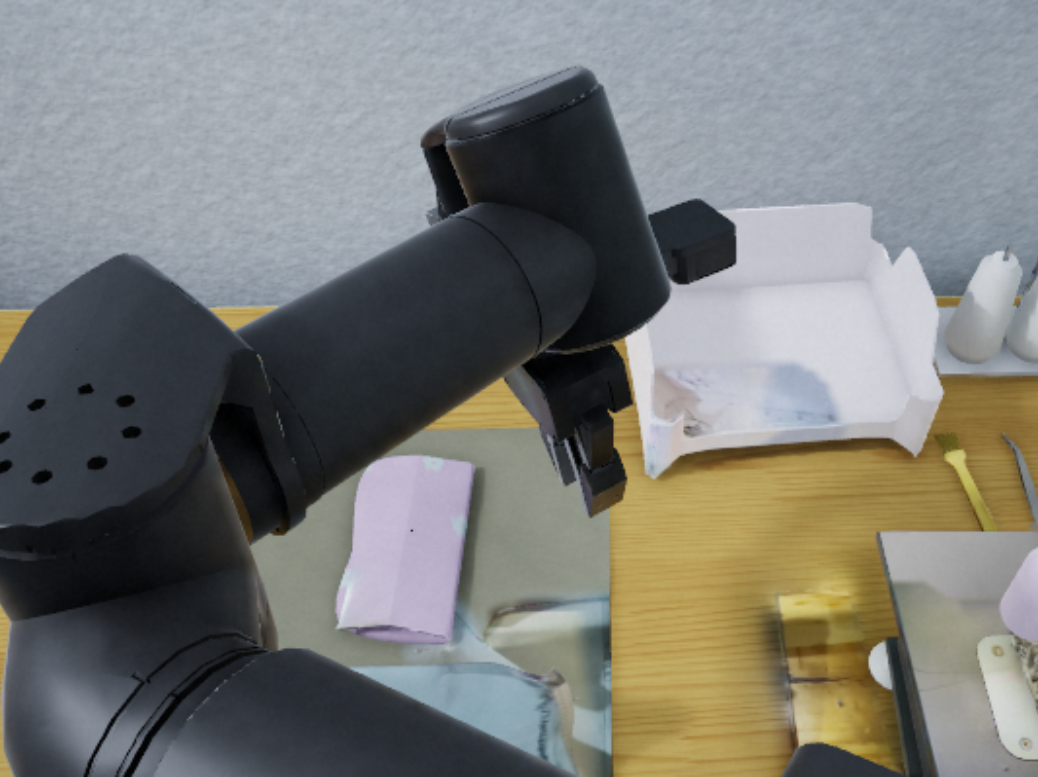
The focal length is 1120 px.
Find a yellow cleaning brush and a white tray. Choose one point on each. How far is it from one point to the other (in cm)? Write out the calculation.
Yellow cleaning brush: pixel (986, 522), depth ≈ 93.0 cm
White tray: pixel (820, 341), depth ≈ 102.2 cm
Gap across the image ≈ 19.7 cm
Depth gap = 102.2 − 93.0 = 9.2 cm
Total distance = √(gap across the image² + depth gap²) = √(19.7² + 9.2²) = 21.7 cm
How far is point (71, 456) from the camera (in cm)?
32.9
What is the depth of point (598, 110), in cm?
50.1
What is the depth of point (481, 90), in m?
0.957
